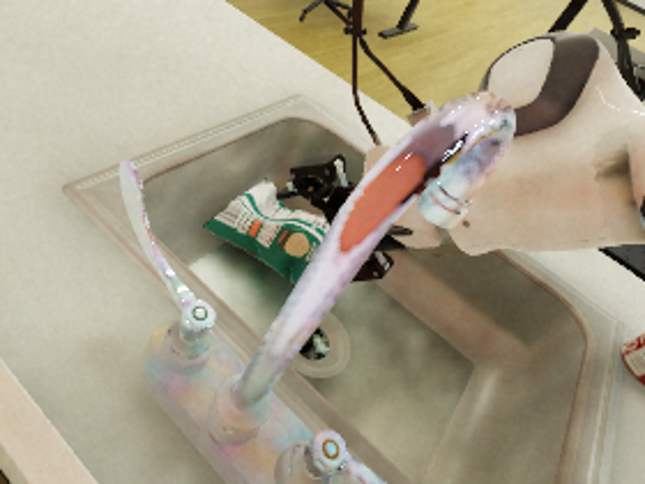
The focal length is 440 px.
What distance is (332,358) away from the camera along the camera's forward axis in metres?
0.497

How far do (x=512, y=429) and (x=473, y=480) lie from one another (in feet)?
0.227

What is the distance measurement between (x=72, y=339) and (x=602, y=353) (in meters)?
0.491

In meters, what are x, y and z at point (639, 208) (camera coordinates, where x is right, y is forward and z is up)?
(0.178, 0.286, 0.023)

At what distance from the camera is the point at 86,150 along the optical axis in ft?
1.258

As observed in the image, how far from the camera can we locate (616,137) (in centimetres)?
28.9

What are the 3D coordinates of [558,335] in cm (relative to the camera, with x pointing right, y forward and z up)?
(24.7, 53.3, -9.8)

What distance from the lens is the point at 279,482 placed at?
0.251 meters

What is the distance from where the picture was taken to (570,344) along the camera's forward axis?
0.516m

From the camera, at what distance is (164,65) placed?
0.528 m

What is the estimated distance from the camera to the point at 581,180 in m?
0.294

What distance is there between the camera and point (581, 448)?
0.396 meters

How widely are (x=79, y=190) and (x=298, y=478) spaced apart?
0.936 ft

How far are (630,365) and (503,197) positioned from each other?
0.895ft
